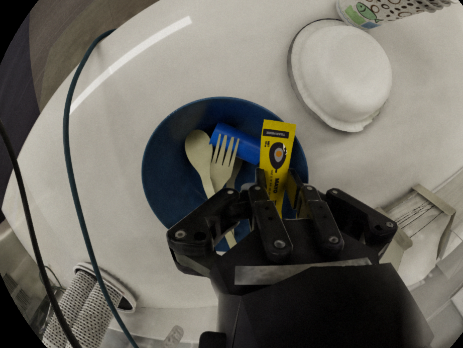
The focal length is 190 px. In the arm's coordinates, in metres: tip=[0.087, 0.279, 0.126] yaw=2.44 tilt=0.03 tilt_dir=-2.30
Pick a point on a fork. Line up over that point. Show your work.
Fork: pixel (222, 171)
Going straight down, the gripper lands at: (266, 156)
Gap right in the image ≈ -0.051 m
Gap up in the image ≈ -0.006 m
Image right, in the arm's axes = (cos(yaw), sin(yaw)) = (cos(2.44), sin(2.44)) = (-0.764, 0.645)
Image up, in the arm's axes = (-sin(yaw), cos(yaw)) = (-0.645, -0.764)
Move = gap right × image right + gap up × image up = -0.051 × (-0.764, 0.645) + (-0.006) × (-0.645, -0.764) = (0.043, -0.028) m
Target = tip + move = (0.087, 0.279) + (0.043, -0.028) = (0.130, 0.251) m
Distance to move = √(0.043² + (-0.028)²) = 0.051 m
Lined up before the move (within 0.02 m)? 0.051 ≥ 0.02, so no
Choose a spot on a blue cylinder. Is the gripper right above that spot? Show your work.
Blue cylinder: pixel (252, 148)
Going straight down, the gripper lands at: (266, 156)
Gap right in the image ≈ -0.018 m
Gap up in the image ≈ 0.019 m
Image right, in the arm's axes = (cos(yaw), sin(yaw)) = (cos(2.44), sin(2.44)) = (-0.764, 0.645)
Image up, in the arm's axes = (-sin(yaw), cos(yaw)) = (-0.645, -0.764)
Move = gap right × image right + gap up × image up = -0.018 × (-0.764, 0.645) + 0.019 × (-0.645, -0.764) = (0.001, -0.026) m
Target = tip + move = (0.087, 0.279) + (0.001, -0.026) = (0.088, 0.253) m
Distance to move = √(0.001² + (-0.026)²) = 0.026 m
Lined up (within 0.02 m)? 0.026 ≥ 0.02, so no
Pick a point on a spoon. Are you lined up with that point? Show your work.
Spoon: pixel (197, 151)
Going straight down, the gripper lands at: (266, 156)
Gap right in the image ≈ -0.083 m
Gap up in the image ≈ 0.011 m
Image right, in the arm's axes = (cos(yaw), sin(yaw)) = (cos(2.44), sin(2.44)) = (-0.764, 0.645)
Image up, in the arm's axes = (-sin(yaw), cos(yaw)) = (-0.645, -0.764)
Move = gap right × image right + gap up × image up = -0.083 × (-0.764, 0.645) + 0.011 × (-0.645, -0.764) = (0.056, -0.062) m
Target = tip + move = (0.087, 0.279) + (0.056, -0.062) = (0.143, 0.217) m
Distance to move = √(0.056² + (-0.062)²) = 0.084 m
Lined up (within 0.02 m)? 0.084 ≥ 0.02, so no
